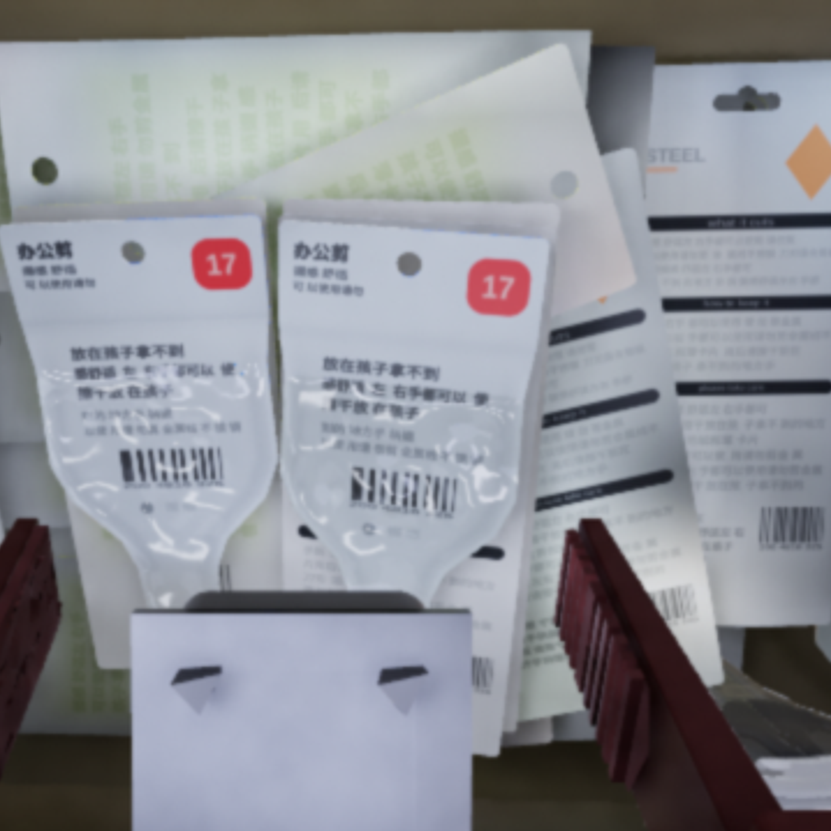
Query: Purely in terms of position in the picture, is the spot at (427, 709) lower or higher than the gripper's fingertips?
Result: lower
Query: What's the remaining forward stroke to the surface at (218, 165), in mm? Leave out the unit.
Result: 184
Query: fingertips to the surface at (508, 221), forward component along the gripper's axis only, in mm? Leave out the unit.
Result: 153
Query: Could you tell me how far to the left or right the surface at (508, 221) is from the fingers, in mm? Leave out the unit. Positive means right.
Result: 62
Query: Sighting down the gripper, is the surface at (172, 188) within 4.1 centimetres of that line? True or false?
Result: false
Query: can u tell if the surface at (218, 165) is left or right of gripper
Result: left
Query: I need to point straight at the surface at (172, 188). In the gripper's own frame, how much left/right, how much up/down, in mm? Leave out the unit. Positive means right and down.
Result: -47, -31
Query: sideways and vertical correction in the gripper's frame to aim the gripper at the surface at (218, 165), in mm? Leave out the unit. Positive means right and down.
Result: -31, -39
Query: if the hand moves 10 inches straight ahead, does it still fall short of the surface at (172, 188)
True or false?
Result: false
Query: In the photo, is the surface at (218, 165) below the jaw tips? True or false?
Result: false
